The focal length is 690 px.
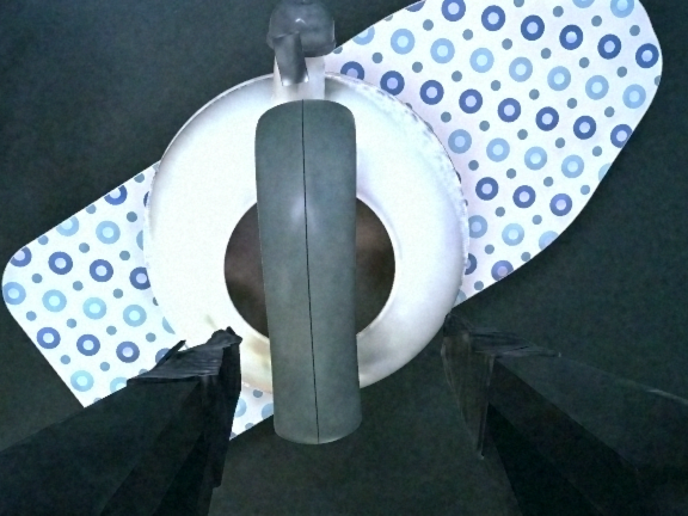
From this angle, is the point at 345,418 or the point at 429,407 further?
the point at 429,407

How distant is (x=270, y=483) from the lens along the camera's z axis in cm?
34.5

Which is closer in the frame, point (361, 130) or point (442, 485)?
point (361, 130)

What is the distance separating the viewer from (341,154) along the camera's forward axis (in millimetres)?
164

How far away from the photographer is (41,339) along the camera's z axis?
28.4 cm

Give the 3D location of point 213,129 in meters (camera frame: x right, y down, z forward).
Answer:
(-0.042, -0.042, 0.224)

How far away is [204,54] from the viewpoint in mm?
296

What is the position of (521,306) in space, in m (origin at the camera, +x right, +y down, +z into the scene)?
(0.085, 0.023, 0.332)

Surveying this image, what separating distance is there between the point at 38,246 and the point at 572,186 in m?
0.217

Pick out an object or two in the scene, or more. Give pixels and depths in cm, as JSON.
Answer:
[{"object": "white dome-shaped container", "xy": [277, 185], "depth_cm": 16.1}]

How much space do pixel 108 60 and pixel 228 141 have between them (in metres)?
0.111

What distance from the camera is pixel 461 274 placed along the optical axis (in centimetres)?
24.4

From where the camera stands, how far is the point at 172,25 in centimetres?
29.3

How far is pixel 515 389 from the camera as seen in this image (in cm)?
11.0

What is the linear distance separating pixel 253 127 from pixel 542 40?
0.127 meters

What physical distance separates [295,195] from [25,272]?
167 mm

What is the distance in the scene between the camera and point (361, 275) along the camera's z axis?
0.931 feet

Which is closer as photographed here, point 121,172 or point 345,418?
point 345,418
